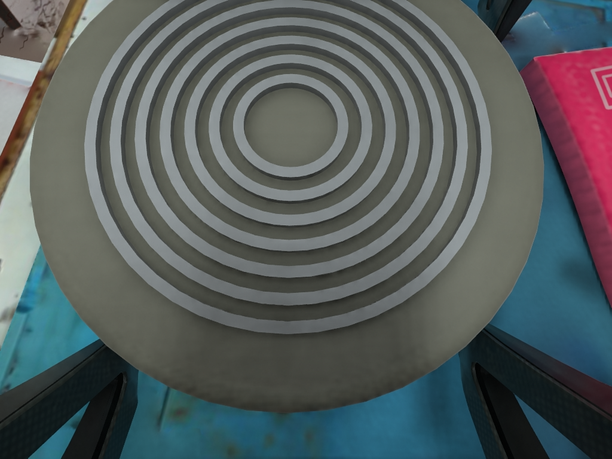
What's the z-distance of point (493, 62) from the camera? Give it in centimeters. 8.5 centimeters
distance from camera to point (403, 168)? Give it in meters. 0.075 meters
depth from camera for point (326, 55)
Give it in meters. 0.084 meters
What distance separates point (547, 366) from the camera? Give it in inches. 2.8 inches
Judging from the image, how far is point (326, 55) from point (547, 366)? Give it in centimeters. 8.7 centimeters
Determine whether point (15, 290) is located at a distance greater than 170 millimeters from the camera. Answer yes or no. No
